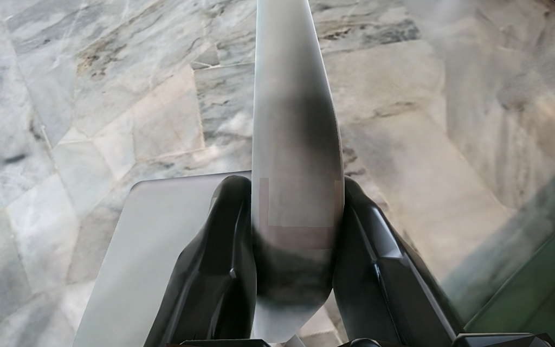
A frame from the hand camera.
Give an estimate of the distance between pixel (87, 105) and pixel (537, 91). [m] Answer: approx. 1.603 m
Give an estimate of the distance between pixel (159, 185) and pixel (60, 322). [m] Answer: approx. 0.491 m
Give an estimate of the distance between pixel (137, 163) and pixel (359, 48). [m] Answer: approx. 0.899 m
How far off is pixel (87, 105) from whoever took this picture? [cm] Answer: approx. 94.1 cm
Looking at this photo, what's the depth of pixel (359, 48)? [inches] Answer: approx. 43.2 in
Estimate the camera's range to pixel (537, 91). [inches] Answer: approx. 41.8 in
